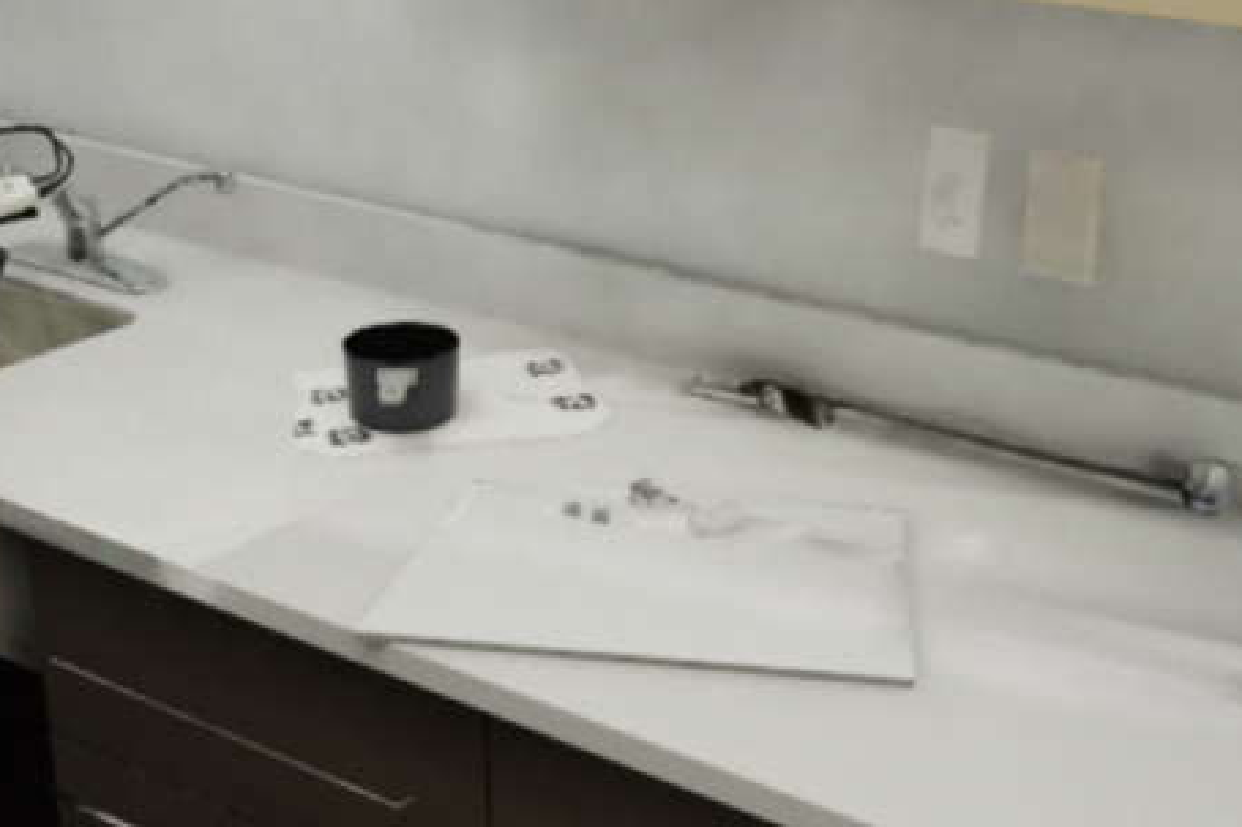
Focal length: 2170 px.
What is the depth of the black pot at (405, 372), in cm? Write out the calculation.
True span: about 10.8 cm
Opposite edges: (344, 378), (458, 378)
Span in pixels = 458 - 344 = 114 px
Distance from the camera = focal length * true span / span in pixels = 2170 * 10.8 / 114 = 205.6 cm
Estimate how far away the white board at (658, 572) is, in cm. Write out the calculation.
True span: about 40.9 cm
Opposite edges: (417, 552), (908, 594)
Span in pixels = sqrt((908 - 417)^2 + (594 - 552)^2) = 493 px
Distance from the camera = focal length * true span / span in pixels = 2170 * 40.9 / 493 = 180.0 cm
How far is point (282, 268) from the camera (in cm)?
254.9
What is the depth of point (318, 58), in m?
2.44
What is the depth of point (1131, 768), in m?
1.50
